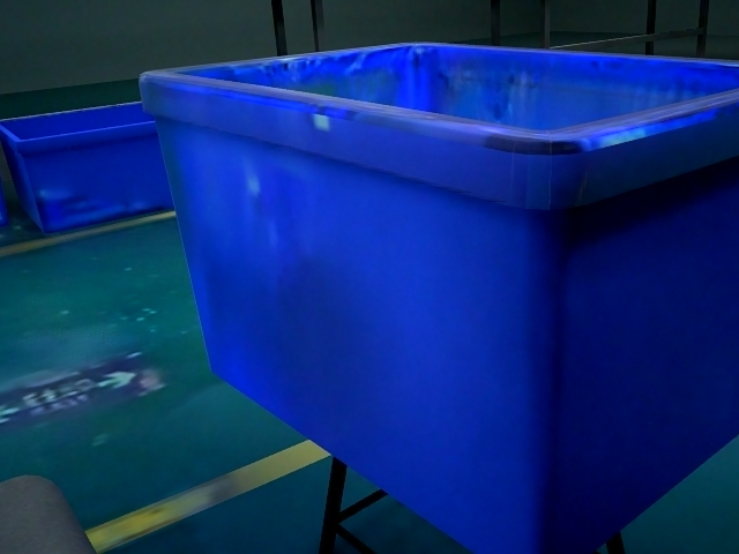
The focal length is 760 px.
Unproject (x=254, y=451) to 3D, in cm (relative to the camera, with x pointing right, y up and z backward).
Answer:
(-17.0, -25.9, -113.7)

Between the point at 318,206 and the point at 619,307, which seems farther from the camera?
the point at 318,206

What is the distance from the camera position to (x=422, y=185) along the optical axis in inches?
18.17

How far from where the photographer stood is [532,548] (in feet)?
1.609

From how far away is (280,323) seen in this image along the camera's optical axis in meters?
0.672

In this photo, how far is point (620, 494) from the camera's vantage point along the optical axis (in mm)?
534

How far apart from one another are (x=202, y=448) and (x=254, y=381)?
0.453 metres

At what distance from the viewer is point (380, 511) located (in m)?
0.985

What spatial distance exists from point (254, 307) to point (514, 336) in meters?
0.325

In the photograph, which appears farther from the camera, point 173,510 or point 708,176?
point 173,510

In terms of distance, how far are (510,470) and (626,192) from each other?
7.37 inches

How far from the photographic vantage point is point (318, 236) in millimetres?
577

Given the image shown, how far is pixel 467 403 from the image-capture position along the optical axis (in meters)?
0.494

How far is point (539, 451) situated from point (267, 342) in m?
0.318

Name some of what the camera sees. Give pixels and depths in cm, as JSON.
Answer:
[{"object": "stool", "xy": [334, 513], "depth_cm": 87.3}]

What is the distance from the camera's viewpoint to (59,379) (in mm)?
1406

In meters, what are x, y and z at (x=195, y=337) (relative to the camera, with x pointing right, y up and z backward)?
(-0.345, -0.120, -1.530)

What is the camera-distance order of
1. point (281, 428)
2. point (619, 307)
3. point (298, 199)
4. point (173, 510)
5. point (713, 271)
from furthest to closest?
point (281, 428), point (173, 510), point (298, 199), point (713, 271), point (619, 307)
